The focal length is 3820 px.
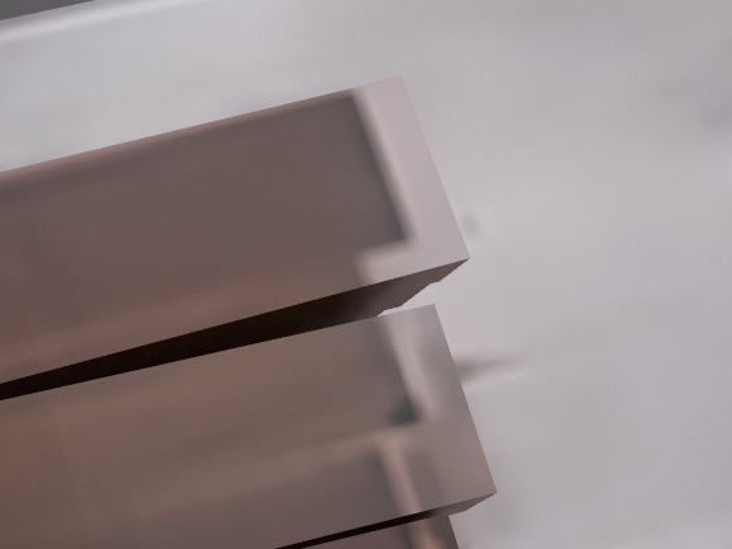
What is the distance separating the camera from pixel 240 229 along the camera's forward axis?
847 mm

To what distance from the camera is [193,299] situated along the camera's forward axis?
83.7cm

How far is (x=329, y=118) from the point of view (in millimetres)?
864

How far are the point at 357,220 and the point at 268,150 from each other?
0.026 m

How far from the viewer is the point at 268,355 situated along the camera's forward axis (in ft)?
2.756

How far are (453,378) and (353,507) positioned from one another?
0.041 metres

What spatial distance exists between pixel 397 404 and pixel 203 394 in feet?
0.151

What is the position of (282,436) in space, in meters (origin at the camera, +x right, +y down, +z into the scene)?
(-0.018, 0.035, 0.835)

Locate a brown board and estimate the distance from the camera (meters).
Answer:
(93, 300), 0.827 meters

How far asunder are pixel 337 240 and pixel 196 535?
0.258 feet

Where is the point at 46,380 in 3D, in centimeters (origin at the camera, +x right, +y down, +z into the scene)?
(-6.9, 2.3, 82.8)

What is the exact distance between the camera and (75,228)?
2.725 feet

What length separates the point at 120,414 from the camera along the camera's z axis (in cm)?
82.1

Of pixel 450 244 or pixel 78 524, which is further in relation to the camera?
pixel 450 244

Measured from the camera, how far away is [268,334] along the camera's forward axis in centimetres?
87.3

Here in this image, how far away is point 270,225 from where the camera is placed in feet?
2.788
